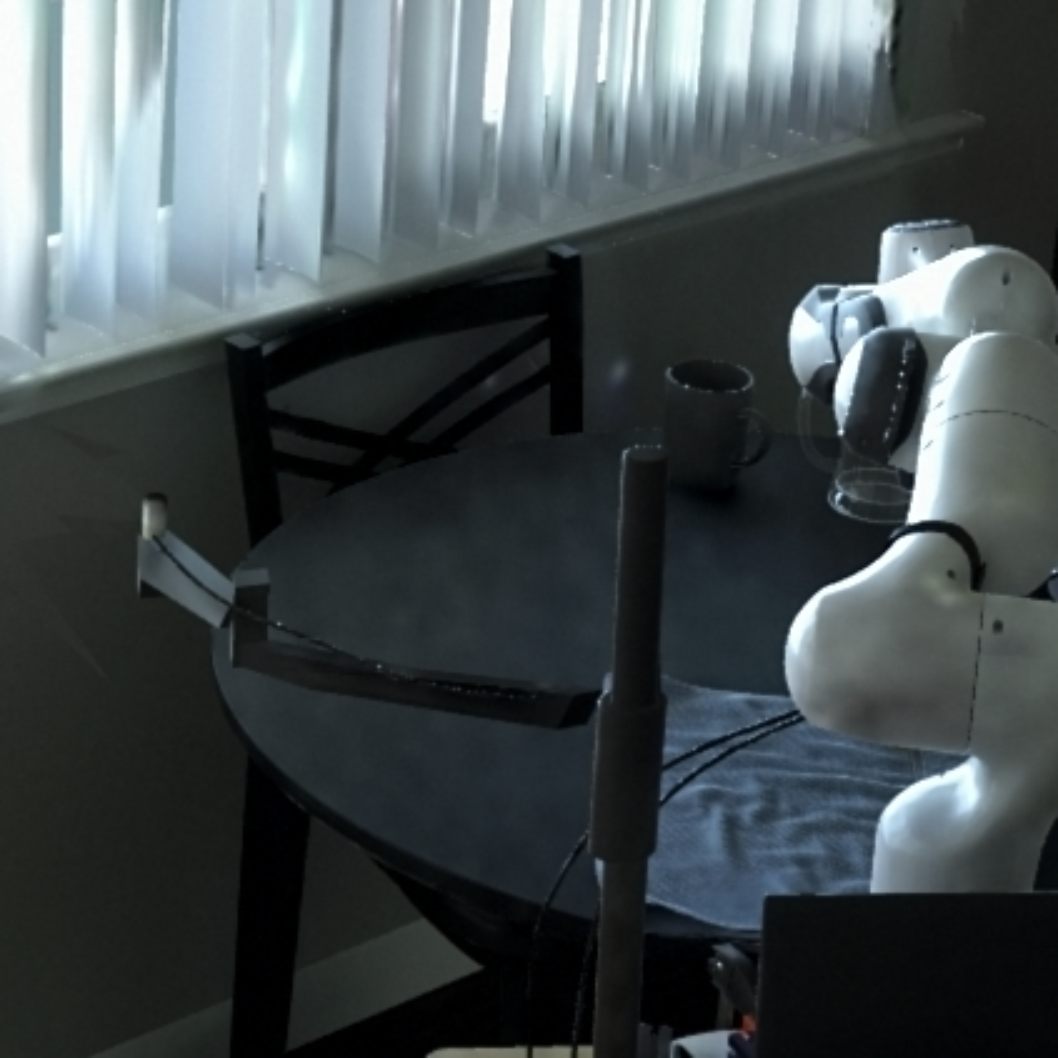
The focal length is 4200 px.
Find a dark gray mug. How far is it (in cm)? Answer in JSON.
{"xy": [709, 461], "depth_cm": 408.5}
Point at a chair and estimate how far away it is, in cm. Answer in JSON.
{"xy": [283, 363], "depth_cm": 411.1}
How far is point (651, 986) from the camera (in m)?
4.676
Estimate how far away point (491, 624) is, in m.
3.804
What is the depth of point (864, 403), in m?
3.093
